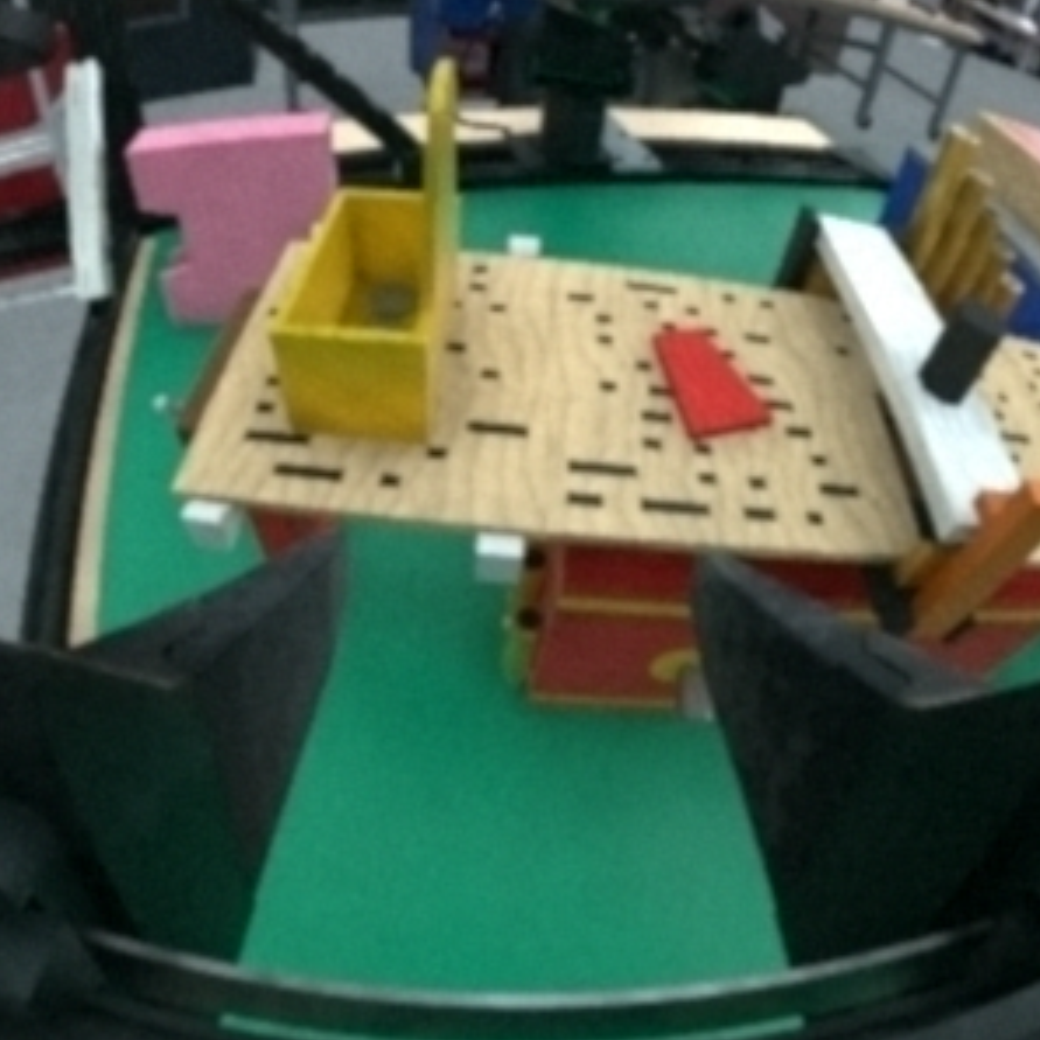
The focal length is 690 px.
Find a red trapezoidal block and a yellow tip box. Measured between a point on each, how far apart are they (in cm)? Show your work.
Red trapezoidal block: pixel (684, 365), depth ≈ 19.1 cm
Yellow tip box: pixel (327, 295), depth ≈ 18.3 cm
Gap in the image plane ≈ 10.2 cm
Depth gap = 19.1 - 18.3 = 0.8 cm
Distance = sqrt(gap in the image plane^2 + depth gap^2) = sqrt(10.2^2 + 0.8^2) = 10.2 cm
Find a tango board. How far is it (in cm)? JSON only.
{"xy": [1031, 218], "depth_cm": 29.4}
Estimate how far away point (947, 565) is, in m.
0.14
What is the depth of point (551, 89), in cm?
50.7
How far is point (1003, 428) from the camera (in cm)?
19.1
